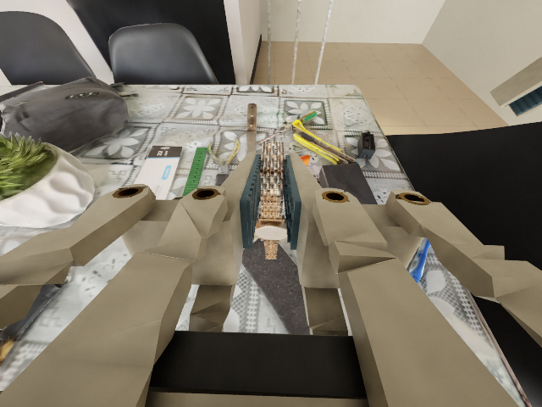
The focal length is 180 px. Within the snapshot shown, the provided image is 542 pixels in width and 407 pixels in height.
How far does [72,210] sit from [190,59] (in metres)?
0.680

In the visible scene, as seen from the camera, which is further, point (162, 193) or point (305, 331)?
point (162, 193)

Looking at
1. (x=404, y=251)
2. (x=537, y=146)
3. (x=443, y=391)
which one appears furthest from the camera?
(x=537, y=146)

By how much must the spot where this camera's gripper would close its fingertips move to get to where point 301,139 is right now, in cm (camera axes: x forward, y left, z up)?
(27.9, -6.5, 11.8)

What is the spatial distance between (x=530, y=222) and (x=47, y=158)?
3.338ft

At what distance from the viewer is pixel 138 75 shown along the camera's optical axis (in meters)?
0.686

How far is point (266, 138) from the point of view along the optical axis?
0.396 metres

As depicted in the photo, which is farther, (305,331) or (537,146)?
(537,146)

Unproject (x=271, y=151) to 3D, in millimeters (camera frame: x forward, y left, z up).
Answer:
(98, 0, 28)

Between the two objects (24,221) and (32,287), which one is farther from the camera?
(24,221)

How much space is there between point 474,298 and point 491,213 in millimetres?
250

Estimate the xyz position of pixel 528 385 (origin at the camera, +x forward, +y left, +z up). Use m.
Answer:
(0.294, -0.423, -0.298)

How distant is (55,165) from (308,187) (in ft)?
1.212

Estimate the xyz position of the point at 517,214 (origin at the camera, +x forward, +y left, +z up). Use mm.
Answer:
(481, -663, -28)

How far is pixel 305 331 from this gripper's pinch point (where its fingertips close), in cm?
20.7

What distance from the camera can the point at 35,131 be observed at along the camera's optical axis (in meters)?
0.327

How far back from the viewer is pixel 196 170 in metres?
0.349

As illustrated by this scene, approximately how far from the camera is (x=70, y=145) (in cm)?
36.2

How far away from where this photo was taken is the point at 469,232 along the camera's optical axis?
0.109 ft

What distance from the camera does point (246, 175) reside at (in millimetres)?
68

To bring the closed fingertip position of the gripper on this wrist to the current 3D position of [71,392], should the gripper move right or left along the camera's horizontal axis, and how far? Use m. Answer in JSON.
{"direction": "left", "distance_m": 0.017}

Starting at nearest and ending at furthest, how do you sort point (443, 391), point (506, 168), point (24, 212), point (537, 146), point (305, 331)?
point (443, 391) < point (305, 331) < point (24, 212) < point (537, 146) < point (506, 168)

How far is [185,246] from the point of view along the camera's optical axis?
0.028m

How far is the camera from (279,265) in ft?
0.830

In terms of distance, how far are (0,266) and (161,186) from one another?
34.9cm

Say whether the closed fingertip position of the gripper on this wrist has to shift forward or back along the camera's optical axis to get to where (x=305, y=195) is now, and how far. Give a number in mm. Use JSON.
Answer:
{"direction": "back", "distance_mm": 48}

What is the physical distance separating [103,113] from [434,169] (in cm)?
93.0
